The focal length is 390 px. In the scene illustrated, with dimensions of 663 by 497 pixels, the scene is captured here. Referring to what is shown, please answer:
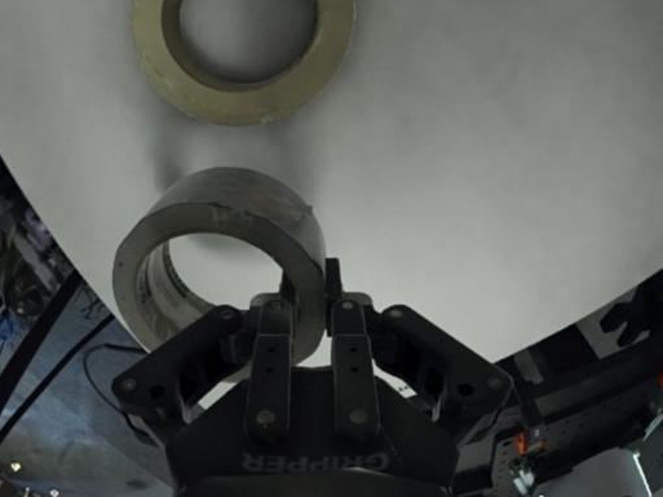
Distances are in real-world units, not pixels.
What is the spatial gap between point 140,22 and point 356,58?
0.12 meters

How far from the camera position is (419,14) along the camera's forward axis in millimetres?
188

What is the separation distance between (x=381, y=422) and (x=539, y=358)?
0.49 metres

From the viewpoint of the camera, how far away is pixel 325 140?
22.5 cm

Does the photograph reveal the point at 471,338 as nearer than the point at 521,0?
No

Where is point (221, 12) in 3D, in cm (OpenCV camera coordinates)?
(-6.0, -12.9, 18.2)

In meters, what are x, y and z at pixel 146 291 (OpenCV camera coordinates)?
(-0.090, 0.022, 0.178)

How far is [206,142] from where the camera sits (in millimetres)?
221

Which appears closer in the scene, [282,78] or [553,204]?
[282,78]

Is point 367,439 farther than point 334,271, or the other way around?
point 334,271

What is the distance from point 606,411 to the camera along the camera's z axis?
37.3cm

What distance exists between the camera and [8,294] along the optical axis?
2.027 ft

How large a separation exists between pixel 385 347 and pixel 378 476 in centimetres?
8.2

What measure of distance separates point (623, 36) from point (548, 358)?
418 mm

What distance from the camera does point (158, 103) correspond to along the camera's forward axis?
0.677 ft

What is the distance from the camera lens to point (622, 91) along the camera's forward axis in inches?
8.34

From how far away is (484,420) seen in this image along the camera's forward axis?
0.380 ft
